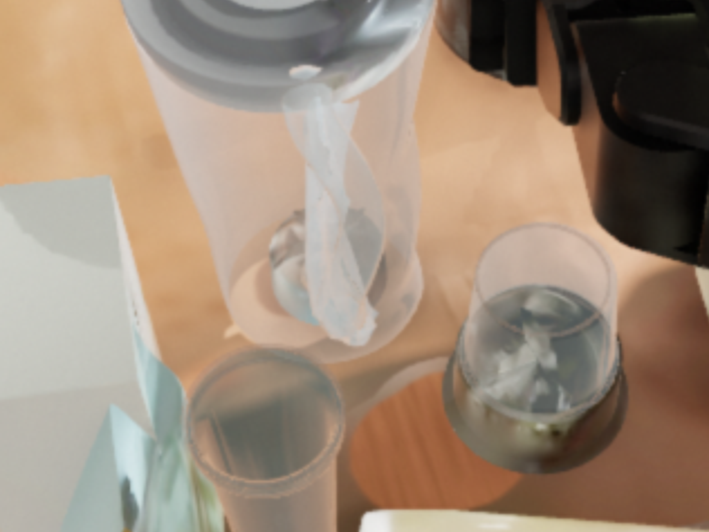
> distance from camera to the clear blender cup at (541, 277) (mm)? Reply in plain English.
It's about 741 millimeters away.
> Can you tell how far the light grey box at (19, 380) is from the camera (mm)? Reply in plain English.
Roughly 645 millimeters.
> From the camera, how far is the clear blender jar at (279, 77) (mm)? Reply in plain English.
Maybe 636 millimeters.
